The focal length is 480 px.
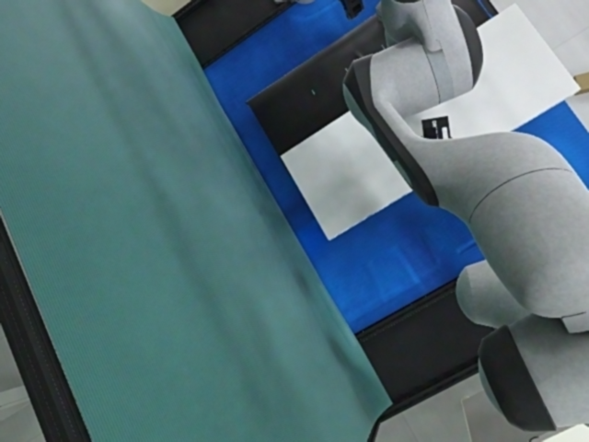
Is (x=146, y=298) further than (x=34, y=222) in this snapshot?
Yes

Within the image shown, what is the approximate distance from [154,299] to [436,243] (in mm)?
778

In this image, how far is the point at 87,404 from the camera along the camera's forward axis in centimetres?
36.9

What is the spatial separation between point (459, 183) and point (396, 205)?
69.0cm

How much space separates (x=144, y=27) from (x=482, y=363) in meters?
1.05

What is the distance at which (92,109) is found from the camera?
0.65m

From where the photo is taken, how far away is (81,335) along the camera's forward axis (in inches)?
15.83

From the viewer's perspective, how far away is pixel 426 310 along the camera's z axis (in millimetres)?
1125

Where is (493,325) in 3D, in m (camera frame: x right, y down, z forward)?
(0.308, 0.161, 0.739)

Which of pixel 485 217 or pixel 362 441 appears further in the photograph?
pixel 362 441

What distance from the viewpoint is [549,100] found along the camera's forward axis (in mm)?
922

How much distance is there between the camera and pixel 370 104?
1.977 ft

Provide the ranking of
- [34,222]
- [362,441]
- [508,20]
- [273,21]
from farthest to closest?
[273,21]
[508,20]
[362,441]
[34,222]

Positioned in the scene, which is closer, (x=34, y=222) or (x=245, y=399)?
(x=34, y=222)

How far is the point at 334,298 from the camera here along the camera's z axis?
3.882ft

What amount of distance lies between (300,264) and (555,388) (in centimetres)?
77.4

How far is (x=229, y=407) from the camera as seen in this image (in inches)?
21.63

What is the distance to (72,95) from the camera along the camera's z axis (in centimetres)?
62.4

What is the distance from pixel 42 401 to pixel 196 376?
18.8cm

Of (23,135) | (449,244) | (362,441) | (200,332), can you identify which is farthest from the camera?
(449,244)

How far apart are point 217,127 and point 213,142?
10.7 centimetres

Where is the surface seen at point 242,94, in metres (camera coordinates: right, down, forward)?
(-0.142, -0.345, 1.304)

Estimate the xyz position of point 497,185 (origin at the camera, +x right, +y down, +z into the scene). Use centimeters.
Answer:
(18.8, -3.3, 44.3)
